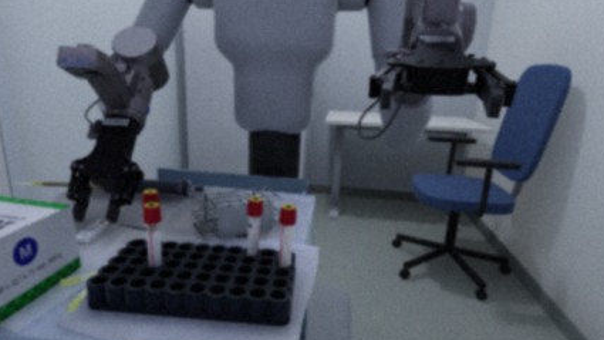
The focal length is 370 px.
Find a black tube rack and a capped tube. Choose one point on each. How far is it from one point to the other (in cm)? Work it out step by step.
Black tube rack: at (223, 275), depth ≈ 35.1 cm
Capped tube: at (286, 255), depth ≈ 36.4 cm
Gap in the image plane ≈ 6.1 cm
Depth gap = 36.4 − 35.1 = 1.3 cm
Distance = √(gap in the image plane² + depth gap²) = √(6.1² + 1.3²) = 6.2 cm
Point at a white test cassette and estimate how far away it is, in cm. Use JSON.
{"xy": [88, 235], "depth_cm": 46.1}
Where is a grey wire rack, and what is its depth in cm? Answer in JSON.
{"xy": [226, 221], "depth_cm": 46.8}
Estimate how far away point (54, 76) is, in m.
1.526
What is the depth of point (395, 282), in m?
1.829
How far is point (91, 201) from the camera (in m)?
0.583
